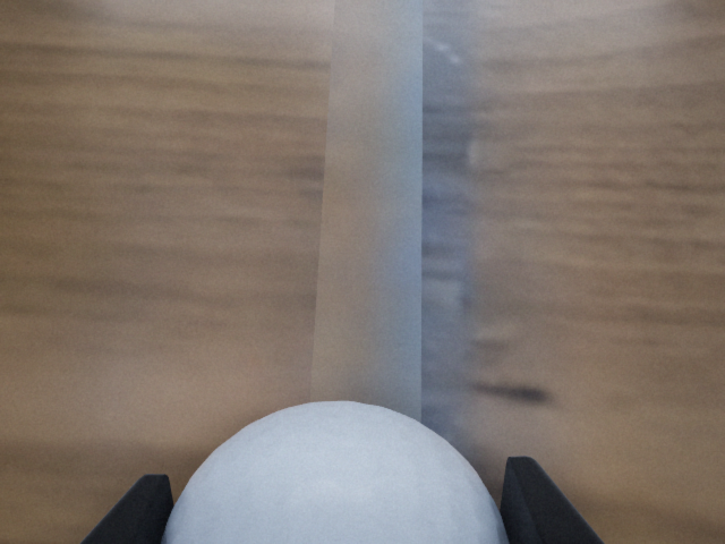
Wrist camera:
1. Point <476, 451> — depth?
0.136m
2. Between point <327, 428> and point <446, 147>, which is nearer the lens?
Point <327, 428>
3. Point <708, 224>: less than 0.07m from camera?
No
